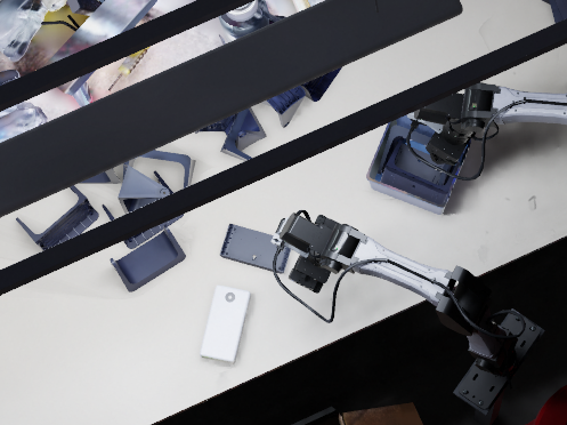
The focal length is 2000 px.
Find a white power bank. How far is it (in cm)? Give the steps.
Pixel: (231, 333)
Edges: (216, 360), (234, 287)
Apparent span = sqrt((234 - 216)^2 + (360 - 287)^2) = 75 px
Physical span ≈ 15.2 cm
Distance = focal length * physical span / apparent span = 2000 * 15.2 / 75 = 405.3 cm
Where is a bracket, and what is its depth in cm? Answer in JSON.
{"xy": [185, 161], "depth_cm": 407.0}
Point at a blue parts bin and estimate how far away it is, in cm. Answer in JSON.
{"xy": [406, 122], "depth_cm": 409.4}
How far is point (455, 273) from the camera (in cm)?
359.8
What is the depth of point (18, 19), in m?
3.676
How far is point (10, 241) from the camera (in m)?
4.105
